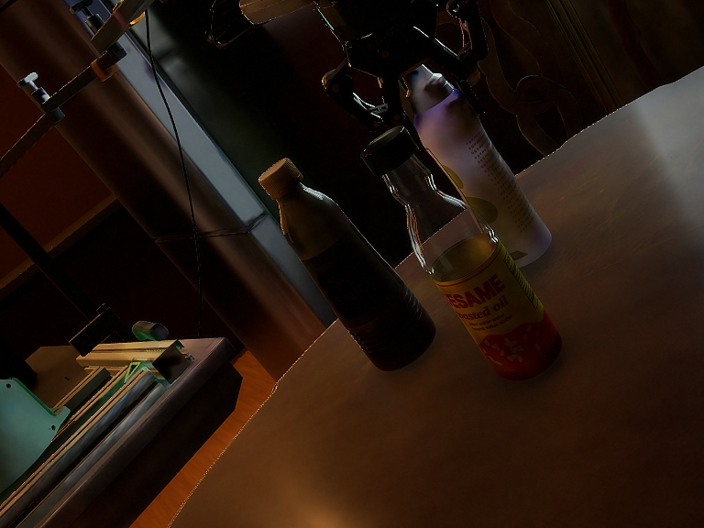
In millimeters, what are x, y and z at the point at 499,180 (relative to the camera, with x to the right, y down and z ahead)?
(128, -73, 601)

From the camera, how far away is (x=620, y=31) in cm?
124.8

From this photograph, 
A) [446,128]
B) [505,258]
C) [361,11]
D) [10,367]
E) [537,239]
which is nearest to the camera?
[505,258]

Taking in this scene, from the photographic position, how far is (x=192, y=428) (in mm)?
935

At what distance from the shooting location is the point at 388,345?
0.608m

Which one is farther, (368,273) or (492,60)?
(492,60)

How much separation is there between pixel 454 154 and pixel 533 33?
0.814 metres

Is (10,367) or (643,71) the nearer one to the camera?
(643,71)

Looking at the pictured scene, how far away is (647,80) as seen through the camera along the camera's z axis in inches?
49.76

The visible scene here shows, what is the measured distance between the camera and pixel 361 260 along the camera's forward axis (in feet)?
1.930

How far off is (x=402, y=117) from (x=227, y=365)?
0.519 meters

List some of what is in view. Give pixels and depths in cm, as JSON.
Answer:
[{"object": "wooden chair", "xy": [533, 100], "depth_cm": 132.3}, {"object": "dark bottle", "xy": [363, 282], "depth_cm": 58.9}, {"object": "clear glass bottle", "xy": [462, 236], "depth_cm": 45.8}]

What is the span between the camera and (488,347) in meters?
0.495

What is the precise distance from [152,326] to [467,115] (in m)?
0.597

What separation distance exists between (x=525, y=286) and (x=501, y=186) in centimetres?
14.4

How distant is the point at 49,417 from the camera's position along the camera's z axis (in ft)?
2.956

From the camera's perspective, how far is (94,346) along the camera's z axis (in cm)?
123.7

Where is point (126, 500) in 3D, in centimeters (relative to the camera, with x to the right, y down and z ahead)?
(-28.5, 30.0, 87.4)
